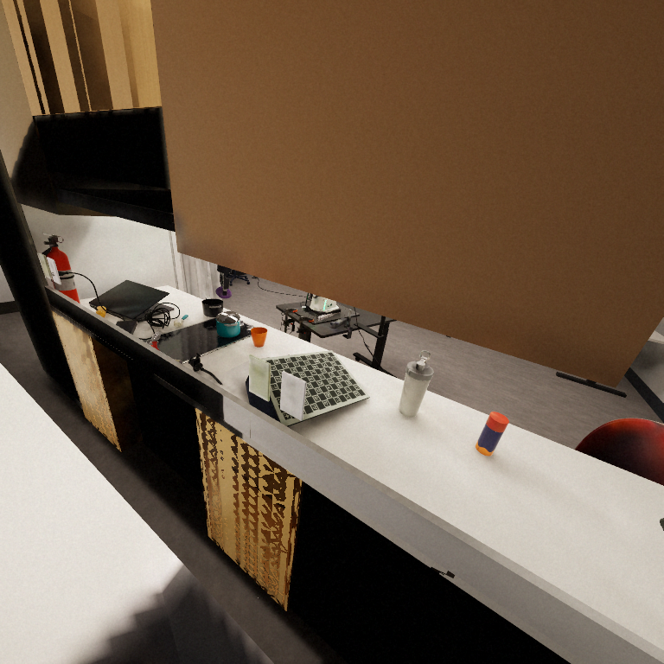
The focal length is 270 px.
Distance of the surface at x=53, y=307 relative to the cylindrical canister seen at x=494, y=428? A rough figure will do.
2.08 metres
Distance of the surface at x=267, y=205 relative to the shaker bottle seen at x=421, y=377? A rough figure will do.
0.68 metres
Distance of the surface at x=201, y=378 relative to the surface at x=131, y=173? A rough figure will do.
0.60 metres
Distance of the surface at x=648, y=559 relative to the surface at x=483, y=254? A rough figure will do.
0.87 metres
how far away is the cylindrical canister seen at x=494, y=428 from the camera in this shot
A rough figure will do.
0.82 metres
